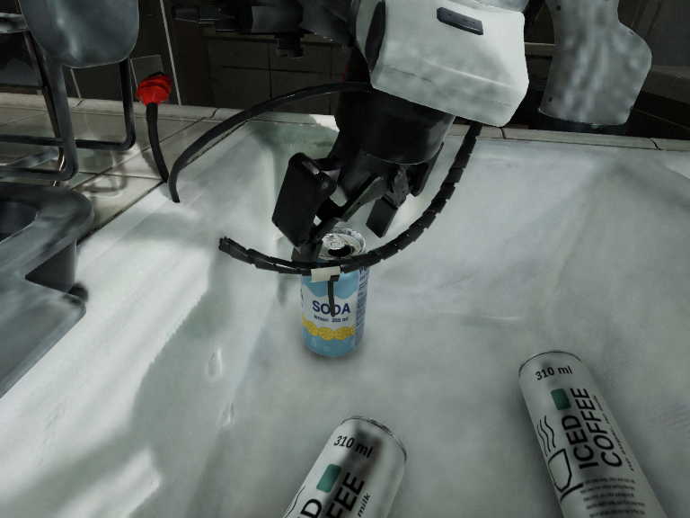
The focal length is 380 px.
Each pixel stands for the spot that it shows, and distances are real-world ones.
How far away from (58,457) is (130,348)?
0.04 metres

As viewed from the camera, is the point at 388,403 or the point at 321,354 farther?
the point at 321,354

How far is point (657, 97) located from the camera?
3.676 ft

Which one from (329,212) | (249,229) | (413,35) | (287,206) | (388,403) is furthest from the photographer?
(388,403)

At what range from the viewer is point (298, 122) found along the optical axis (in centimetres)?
39.8

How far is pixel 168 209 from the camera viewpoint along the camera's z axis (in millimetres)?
214

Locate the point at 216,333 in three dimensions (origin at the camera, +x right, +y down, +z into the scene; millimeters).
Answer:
(-89, 51, 261)

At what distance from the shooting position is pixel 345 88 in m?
0.20

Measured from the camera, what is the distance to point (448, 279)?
438 millimetres

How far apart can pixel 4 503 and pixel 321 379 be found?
0.27 m

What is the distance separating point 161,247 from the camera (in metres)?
0.19

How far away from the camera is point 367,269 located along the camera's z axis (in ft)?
1.12

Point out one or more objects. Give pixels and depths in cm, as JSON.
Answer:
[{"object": "silver coffee can", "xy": [610, 486], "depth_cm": 23.6}]

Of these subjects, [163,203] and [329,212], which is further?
[329,212]

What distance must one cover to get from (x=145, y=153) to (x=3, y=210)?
163mm

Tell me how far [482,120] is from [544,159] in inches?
9.29

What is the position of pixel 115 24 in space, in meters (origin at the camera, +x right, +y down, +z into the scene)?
(-0.066, -0.067, 0.108)

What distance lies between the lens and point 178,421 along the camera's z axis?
0.22m
